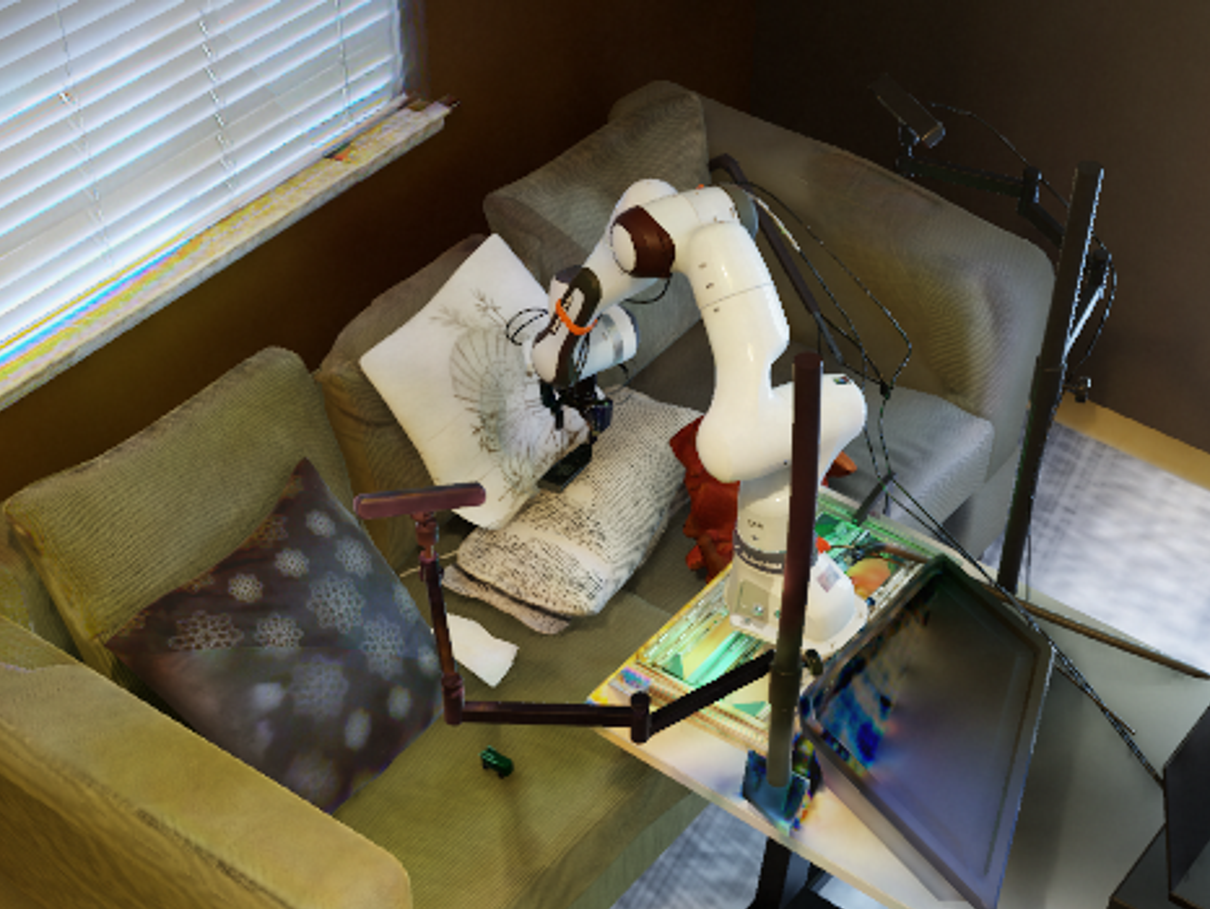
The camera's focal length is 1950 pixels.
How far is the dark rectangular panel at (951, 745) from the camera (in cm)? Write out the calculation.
True size ≈ 36.3 cm
Edge pixels: (869, 828), (1051, 647)
Size in pixels = √((1051 - 869)² + (828 - 647)²) = 257 px
Depth = focal length × true size / size in pixels = 1950 × 36.3 / 257 = 275.4 cm
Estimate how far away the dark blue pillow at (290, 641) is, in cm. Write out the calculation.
True size ≈ 43.2 cm
Edge pixels: (217, 563), (396, 755)
Size in pixels = √((396 - 217)² + (755 - 563)²) = 262 px
Depth = focal length × true size / size in pixels = 1950 × 43.2 / 262 = 321.5 cm
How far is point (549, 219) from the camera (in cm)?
361.5
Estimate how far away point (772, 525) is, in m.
2.810
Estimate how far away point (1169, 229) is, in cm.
422.4
